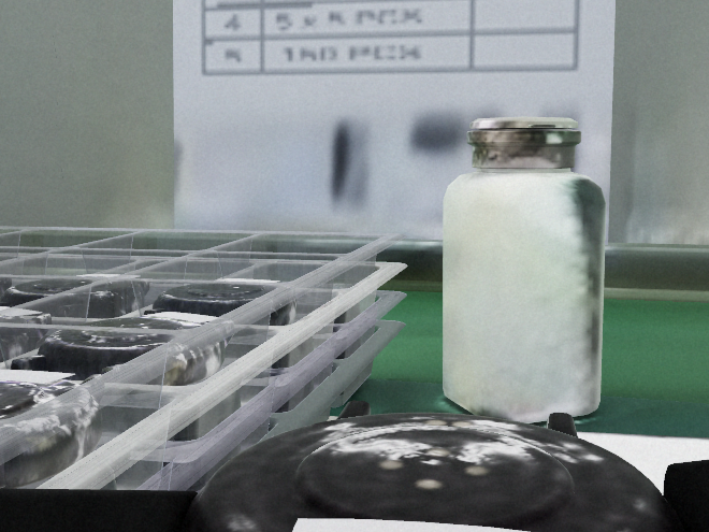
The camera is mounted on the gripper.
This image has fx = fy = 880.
The spot at x=276, y=109 has a depth from the camera of sixty-three centimetres.
Of the white dispenser bottle at x=537, y=268 and the spot at x=620, y=390, nearest the camera position is the white dispenser bottle at x=537, y=268.
The estimated depth of the spot at x=147, y=123 from the camera is sixty-nine centimetres.
Of the spot at x=274, y=519 and the spot at x=516, y=13, the one with the larger depth is the spot at x=516, y=13.
In this image, the depth of the spot at x=525, y=521 is roughly seven centimetres.
From the viewpoint of this photo, the spot at x=17, y=129 is seventy-two centimetres away.
The segment joining the spot at x=516, y=13 and the white dispenser bottle at x=537, y=268 has a length of thirty-four centimetres.
